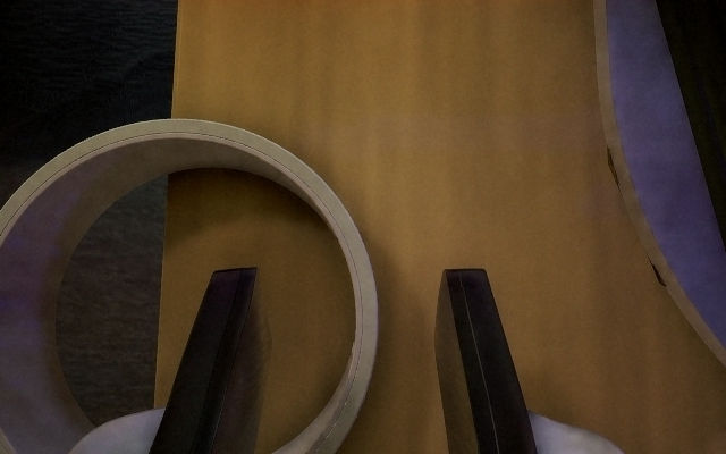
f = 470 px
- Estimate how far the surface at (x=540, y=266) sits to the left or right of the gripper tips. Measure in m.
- Right by 0.049 m.
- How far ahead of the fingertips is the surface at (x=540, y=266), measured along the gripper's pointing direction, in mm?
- ~32 mm.
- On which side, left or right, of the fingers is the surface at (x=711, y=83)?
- Right.
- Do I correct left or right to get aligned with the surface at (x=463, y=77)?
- Right.
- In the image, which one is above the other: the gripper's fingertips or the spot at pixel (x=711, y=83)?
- The spot at pixel (x=711, y=83).
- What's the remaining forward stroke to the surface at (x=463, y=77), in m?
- ~0.067 m.
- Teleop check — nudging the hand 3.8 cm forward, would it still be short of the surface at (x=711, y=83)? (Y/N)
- Y.
